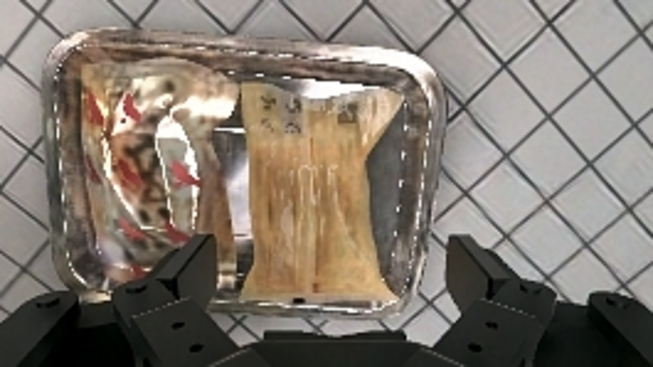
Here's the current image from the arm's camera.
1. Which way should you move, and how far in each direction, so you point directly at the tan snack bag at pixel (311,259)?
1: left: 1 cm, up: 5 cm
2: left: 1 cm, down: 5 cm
2
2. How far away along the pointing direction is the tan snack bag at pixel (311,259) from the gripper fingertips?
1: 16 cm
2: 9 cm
2
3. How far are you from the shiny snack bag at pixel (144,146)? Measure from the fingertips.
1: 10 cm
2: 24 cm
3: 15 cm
3
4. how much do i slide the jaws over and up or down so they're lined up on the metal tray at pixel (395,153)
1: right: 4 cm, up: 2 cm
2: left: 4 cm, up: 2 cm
1
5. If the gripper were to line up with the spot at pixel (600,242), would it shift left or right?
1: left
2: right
2
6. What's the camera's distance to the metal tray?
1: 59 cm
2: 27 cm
2
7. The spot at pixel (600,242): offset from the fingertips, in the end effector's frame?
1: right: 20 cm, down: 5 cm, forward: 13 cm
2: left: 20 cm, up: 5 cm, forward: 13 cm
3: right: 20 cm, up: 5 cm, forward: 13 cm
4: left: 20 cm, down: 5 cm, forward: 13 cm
1
